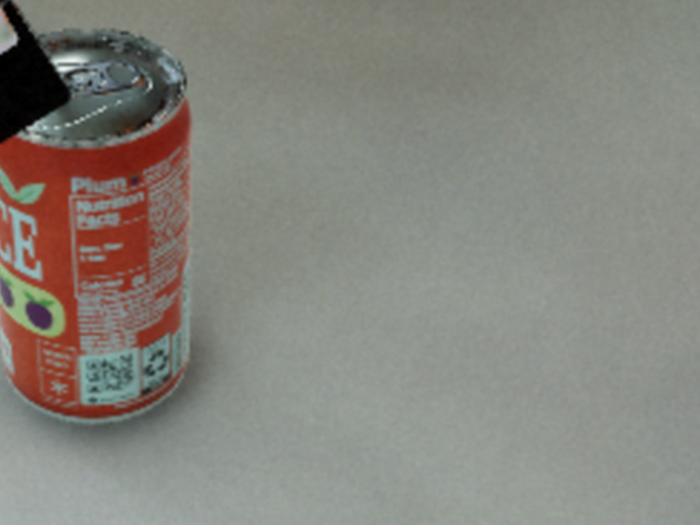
Measured from the camera, the spot at pixel [503, 153] sits behind the spot at pixel [44, 228] by 17 cm.
The distance between the lens and the red can at [81, 282] is 36 cm.
Of the two, the spot at pixel [84, 173] and the spot at pixel [451, 1], the one nearest the camera is the spot at pixel [84, 173].
Going straight from the red can at [81, 282] to the spot at pixel [84, 173] covers 4 cm.
Seen from the camera, the spot at pixel [466, 523] lies at a depth of 39 cm.
